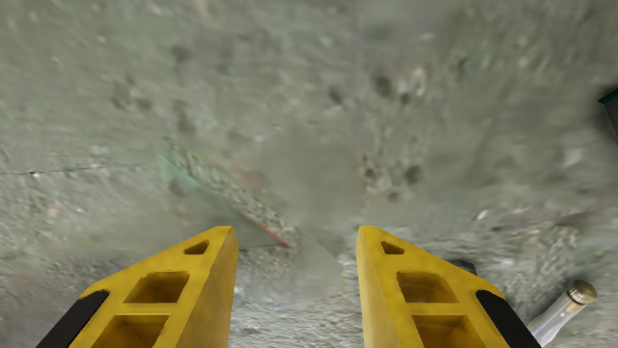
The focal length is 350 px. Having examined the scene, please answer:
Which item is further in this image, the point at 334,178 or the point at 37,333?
the point at 37,333

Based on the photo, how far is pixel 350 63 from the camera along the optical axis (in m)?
0.145

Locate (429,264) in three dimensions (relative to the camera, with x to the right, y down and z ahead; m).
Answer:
(0.029, 0.022, 0.083)

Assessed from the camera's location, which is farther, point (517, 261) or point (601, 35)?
point (517, 261)

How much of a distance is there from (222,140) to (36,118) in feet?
0.283

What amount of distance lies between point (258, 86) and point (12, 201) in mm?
161

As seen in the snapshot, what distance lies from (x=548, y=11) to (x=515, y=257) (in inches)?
6.10

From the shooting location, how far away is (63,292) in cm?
25.1

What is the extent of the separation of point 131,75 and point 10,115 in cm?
6.6

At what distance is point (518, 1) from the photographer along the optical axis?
130mm

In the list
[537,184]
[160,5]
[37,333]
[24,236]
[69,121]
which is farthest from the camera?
[37,333]

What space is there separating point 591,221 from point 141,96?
25.5 centimetres

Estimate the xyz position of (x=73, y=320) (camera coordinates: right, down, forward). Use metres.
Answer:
(-0.046, 0.029, 0.067)

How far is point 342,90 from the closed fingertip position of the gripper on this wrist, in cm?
7.6

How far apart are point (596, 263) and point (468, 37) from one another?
0.631 feet

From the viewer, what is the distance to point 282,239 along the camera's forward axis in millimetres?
214

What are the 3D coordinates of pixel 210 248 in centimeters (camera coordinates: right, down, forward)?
(-2.5, 1.9, 8.8)

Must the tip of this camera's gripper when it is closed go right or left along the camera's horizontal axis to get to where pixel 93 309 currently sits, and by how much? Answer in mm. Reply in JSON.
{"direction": "left", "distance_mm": 40}

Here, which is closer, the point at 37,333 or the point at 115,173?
the point at 115,173

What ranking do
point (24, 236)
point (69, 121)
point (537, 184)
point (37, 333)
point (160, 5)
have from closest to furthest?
point (160, 5)
point (69, 121)
point (537, 184)
point (24, 236)
point (37, 333)

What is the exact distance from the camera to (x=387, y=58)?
0.144 metres

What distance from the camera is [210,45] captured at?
14.1 cm

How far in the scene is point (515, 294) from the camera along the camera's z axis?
0.824 feet

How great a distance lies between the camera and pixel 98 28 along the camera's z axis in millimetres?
137

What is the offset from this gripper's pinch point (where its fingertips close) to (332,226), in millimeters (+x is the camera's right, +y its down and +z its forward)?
(18, 13, 102)

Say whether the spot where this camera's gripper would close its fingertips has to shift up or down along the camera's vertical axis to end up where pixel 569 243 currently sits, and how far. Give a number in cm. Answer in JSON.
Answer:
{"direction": "down", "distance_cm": 2.4}

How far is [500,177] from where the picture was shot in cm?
18.3
